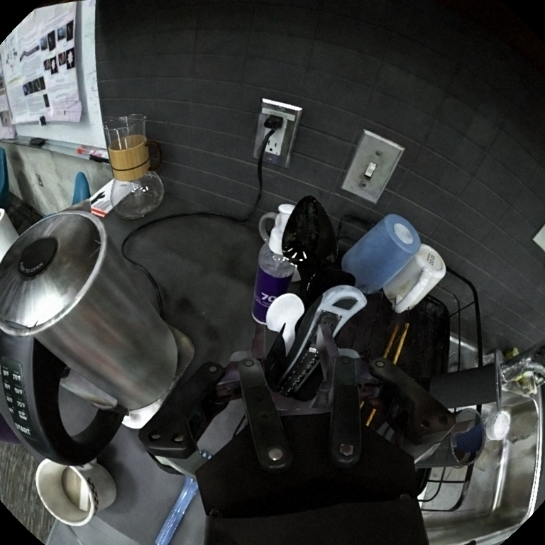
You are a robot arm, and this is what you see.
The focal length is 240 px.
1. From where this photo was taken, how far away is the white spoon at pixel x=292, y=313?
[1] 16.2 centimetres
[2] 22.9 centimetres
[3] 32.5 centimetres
[2]
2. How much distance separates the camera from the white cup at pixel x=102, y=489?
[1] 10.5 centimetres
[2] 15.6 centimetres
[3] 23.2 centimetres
[2]
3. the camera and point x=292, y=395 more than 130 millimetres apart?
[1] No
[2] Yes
[2]
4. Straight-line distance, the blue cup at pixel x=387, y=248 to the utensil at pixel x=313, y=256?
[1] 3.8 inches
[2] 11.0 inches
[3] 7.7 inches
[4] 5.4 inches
[4]
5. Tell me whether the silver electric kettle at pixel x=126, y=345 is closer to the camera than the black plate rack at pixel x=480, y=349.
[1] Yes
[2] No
[1]
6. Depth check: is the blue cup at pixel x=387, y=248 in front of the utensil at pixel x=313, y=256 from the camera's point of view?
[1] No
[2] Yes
[1]
